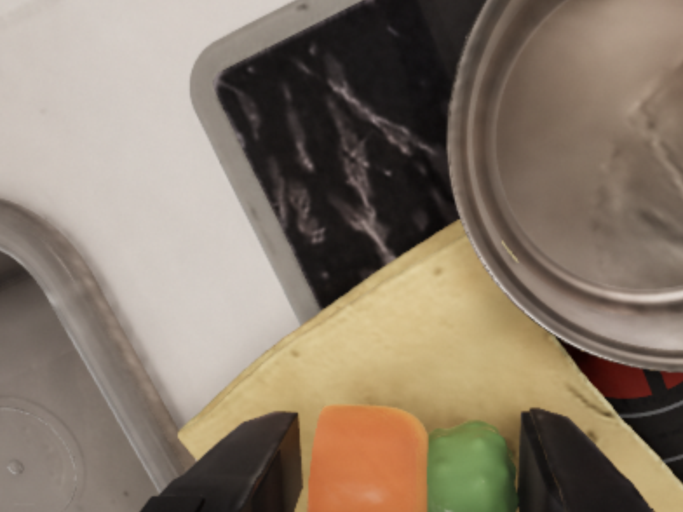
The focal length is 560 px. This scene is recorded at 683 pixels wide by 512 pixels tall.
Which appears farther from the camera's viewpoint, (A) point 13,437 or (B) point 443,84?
(A) point 13,437

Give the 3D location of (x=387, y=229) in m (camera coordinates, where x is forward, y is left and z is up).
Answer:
(0.145, -0.013, 0.007)

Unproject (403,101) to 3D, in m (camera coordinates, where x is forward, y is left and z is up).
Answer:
(0.138, -0.016, 0.038)

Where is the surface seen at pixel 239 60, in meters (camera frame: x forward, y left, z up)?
(0.145, 0.024, 0.049)

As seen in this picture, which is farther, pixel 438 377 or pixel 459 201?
pixel 438 377

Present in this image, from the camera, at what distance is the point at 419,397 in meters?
0.145

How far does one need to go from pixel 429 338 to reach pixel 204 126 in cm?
8.0

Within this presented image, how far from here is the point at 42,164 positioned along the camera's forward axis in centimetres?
16.7

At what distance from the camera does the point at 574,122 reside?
128 millimetres

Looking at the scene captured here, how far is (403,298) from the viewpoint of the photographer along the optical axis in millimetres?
137

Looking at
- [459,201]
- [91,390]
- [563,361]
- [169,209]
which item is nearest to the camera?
[459,201]

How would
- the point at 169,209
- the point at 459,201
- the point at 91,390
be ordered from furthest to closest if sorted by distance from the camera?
the point at 91,390 → the point at 169,209 → the point at 459,201

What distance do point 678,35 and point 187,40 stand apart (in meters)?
0.121

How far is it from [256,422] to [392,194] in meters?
0.064

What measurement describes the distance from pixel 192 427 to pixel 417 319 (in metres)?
0.073

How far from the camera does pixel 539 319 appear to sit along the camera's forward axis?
111mm

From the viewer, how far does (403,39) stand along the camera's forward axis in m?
0.135

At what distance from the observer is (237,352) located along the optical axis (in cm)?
16.6

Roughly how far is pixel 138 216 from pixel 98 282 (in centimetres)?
2.4

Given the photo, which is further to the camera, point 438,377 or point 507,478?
point 438,377

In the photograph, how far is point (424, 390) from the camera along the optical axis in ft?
0.472

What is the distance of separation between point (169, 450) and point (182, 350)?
0.029 meters

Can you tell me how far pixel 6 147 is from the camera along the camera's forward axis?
0.553 feet
